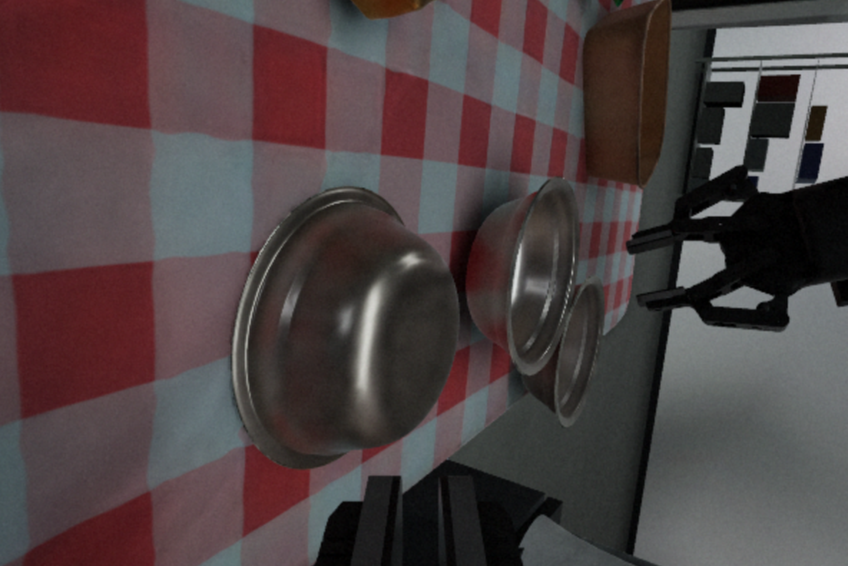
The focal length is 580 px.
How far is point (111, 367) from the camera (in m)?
0.178
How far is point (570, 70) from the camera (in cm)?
49.1
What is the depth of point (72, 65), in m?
0.155
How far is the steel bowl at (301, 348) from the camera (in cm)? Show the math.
True size ≈ 10.7 cm
Edge pixels: (245, 427), (428, 243)
Size in the image = √((428 - 245)² + (427 - 243)²) = 260 px
Distance = focal length · true size / size in the image = 580 · 10.7 / 260 = 23.9 cm
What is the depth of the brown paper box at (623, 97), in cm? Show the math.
True size ≈ 15.4 cm
Edge pixels: (619, 181), (629, 7)
Size in the image = √((629 - 619)² + (181 - 7)²) = 174 px
Distance = focal length · true size / size in the image = 580 · 15.4 / 174 = 51.3 cm
